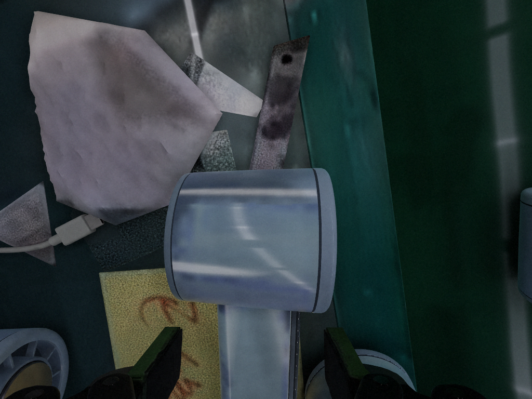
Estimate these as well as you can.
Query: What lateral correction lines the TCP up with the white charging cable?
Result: 4.8 inches to the left.
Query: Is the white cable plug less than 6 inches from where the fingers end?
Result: Yes.
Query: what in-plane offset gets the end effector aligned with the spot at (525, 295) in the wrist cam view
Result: 5.8 inches to the right; 0.7 inches up.
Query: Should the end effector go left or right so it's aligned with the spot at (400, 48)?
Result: Right.
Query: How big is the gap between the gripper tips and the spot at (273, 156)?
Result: Approximately 3.6 inches.
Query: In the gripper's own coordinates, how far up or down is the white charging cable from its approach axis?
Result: 1.7 inches up.
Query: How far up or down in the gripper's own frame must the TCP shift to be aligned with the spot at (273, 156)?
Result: 3.6 inches up.
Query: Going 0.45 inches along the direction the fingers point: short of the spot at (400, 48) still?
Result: Yes.
